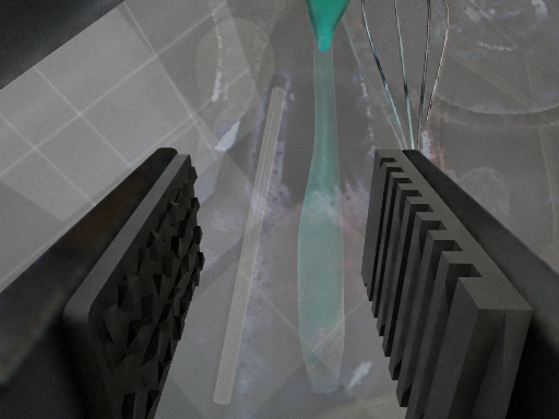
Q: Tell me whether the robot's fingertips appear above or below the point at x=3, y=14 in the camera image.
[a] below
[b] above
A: a
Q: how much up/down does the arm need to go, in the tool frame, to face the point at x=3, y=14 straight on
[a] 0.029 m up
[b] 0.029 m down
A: a
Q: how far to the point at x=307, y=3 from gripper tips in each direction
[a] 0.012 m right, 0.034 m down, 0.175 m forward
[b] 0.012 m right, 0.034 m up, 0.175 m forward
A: b
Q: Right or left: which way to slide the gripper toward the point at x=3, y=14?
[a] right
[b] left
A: b
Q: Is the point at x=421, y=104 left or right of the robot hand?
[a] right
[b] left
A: a
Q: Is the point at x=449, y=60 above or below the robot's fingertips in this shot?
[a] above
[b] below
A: a
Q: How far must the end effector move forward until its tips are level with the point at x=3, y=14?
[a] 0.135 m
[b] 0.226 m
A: a
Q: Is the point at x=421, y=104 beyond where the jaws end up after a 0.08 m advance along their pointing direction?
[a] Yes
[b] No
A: a
